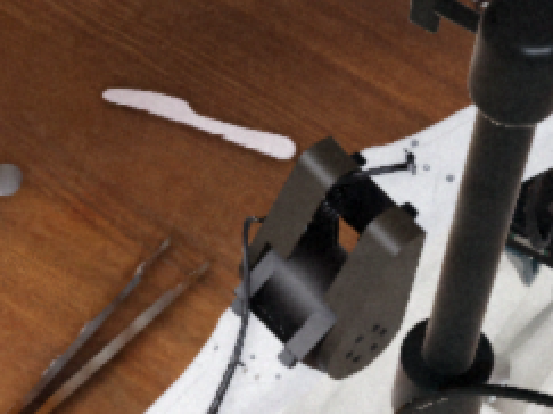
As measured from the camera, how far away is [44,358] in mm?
1469

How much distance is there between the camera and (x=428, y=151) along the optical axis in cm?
113.6

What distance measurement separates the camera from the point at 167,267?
5.008ft

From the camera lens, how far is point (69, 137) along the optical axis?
160.0 centimetres

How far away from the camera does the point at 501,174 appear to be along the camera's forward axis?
0.536 m

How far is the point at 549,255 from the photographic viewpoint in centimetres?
134.6

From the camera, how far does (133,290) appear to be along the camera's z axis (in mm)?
1511

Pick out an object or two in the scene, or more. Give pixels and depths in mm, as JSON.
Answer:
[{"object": "silver utensil", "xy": [1, 176], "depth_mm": 1550}, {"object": "plastic knife", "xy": [235, 133], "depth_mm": 1605}]

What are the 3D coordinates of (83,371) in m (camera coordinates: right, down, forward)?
(-0.148, 0.127, 1.445)

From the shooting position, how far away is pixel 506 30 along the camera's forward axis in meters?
0.488

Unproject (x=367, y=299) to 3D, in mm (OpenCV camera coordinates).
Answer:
(54, 55, 1104)
